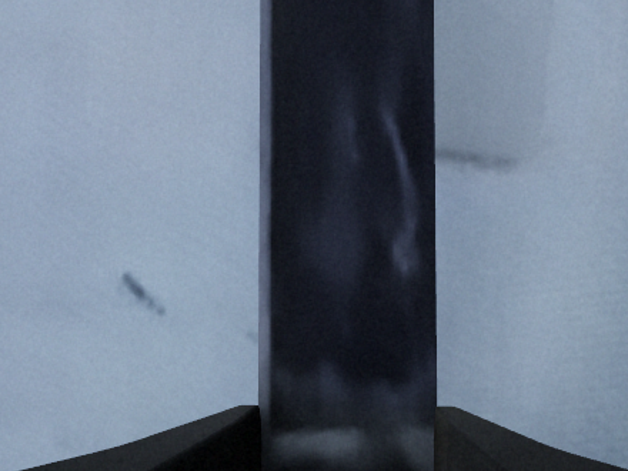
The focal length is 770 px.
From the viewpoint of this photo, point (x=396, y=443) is 9.9 centimeters away.
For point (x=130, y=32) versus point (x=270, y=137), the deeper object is point (x=130, y=32).
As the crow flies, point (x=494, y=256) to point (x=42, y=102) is 9.8 centimeters.
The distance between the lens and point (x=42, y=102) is 16.3 centimeters.
